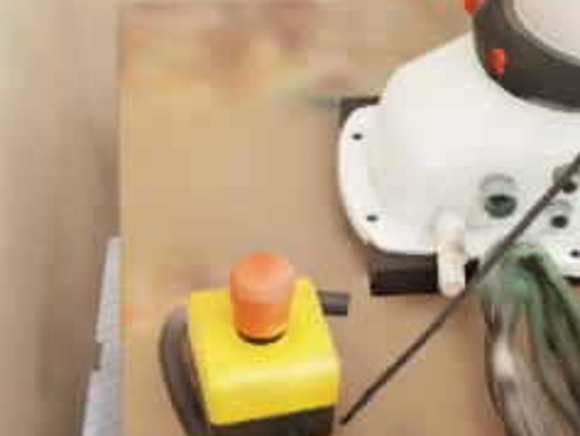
Question: closer to camera: point [111, 383] or point [258, 282]?
Answer: point [258, 282]

Question: Depth to the emergency stop button at [272, 322], please. Use mm.
Answer: 718

Question: Please tell me the depth of point [324, 260] as seen from the camera. Use mm.
Answer: 872

Question: Could you estimate how far point [150, 40] is from the camera? Use mm.
Answer: 1033

Question: Which one is closer to the lens, point [226, 216] or point [23, 64], in this image?
Answer: point [226, 216]

Question: what's the real distance point [111, 383] to point [226, 216]
Use mm.
Answer: 676

Question: Between the emergency stop button at [272, 322] and point [174, 346], what's the distance? Use mm.
Answer: 107

